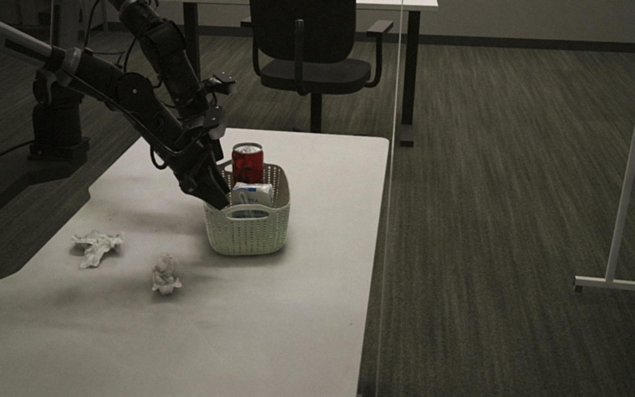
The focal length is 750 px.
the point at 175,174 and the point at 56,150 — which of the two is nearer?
the point at 175,174

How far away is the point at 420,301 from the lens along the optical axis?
8.423 feet

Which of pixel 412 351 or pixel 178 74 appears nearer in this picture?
pixel 178 74

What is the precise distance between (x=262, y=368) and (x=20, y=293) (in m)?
0.426

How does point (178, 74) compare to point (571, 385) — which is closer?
point (178, 74)

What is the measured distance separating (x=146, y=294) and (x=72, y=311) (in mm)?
112

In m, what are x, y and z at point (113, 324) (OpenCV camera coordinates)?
(-0.296, 0.183, 1.090)

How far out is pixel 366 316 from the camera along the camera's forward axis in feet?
3.688

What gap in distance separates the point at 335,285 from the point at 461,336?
4.238 feet

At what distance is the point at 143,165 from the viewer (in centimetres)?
165.3

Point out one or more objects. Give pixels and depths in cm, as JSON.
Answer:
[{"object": "white crumpled tissue", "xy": [95, 255], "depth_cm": 125.3}]

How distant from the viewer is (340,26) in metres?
3.143

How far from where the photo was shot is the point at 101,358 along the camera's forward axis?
40.08 inches

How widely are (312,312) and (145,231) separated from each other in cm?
39.8

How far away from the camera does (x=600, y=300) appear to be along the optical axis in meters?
2.592

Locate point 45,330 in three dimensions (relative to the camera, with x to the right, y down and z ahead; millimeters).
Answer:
(-388, 188, 1075)

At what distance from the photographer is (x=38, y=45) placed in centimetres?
102.4

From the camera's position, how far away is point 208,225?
125.8cm
